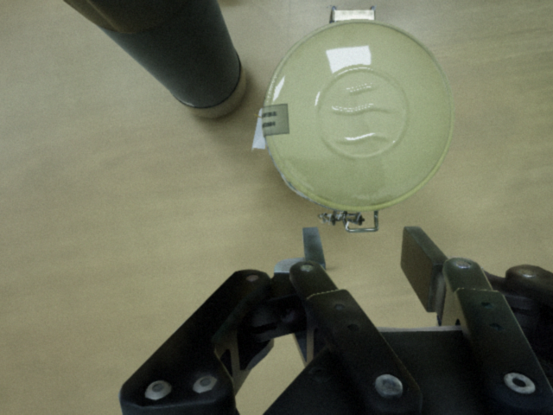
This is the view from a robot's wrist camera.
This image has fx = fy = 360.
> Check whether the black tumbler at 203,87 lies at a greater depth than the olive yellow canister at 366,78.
Yes
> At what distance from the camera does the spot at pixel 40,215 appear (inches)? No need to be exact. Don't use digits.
Fourteen inches
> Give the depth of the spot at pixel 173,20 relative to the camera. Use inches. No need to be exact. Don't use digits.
Seven inches
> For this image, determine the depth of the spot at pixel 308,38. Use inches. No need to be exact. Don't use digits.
Seven inches
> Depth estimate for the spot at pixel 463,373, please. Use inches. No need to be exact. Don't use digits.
Three inches
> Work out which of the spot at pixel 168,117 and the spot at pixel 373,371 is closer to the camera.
The spot at pixel 373,371
